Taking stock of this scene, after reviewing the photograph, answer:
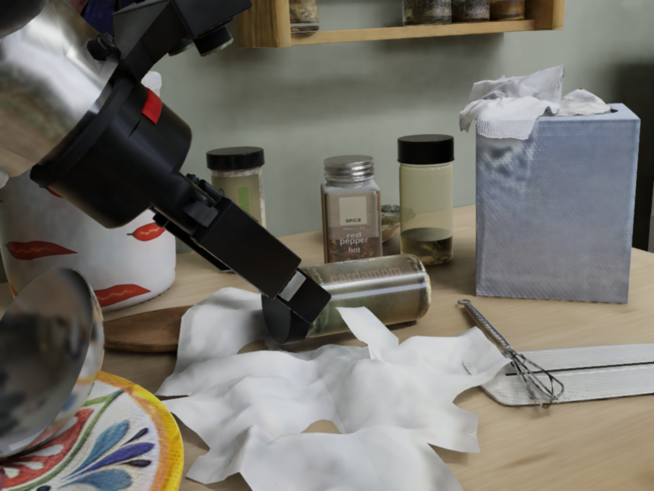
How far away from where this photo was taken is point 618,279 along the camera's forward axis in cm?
51.3

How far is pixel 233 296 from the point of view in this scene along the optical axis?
0.515 metres

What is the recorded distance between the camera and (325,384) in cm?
40.5

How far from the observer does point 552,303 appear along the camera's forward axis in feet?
1.722

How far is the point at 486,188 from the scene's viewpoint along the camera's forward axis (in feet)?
1.713

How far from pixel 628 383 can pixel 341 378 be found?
160 mm

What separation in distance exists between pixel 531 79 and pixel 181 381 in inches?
14.04

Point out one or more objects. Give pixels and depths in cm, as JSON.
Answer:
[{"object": "white crumpled sheet", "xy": [394, 388], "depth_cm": 37.2}, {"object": "blue grey tissue box", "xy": [524, 213], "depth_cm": 51.9}, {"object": "wooden spice shelf", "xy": [272, 15], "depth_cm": 59.9}]

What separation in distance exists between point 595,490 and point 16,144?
30.6cm

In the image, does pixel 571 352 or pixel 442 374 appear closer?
pixel 442 374

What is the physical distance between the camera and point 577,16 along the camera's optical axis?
0.858 m

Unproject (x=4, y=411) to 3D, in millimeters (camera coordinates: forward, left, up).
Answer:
(377, 171, -88)

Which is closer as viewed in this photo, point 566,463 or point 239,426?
point 566,463

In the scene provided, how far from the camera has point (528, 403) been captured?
38.3 cm

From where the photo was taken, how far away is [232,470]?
321 mm

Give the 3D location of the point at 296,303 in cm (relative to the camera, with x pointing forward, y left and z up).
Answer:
(41.5, 1.8, -3.4)

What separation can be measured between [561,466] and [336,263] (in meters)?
0.199

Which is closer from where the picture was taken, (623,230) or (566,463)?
(566,463)
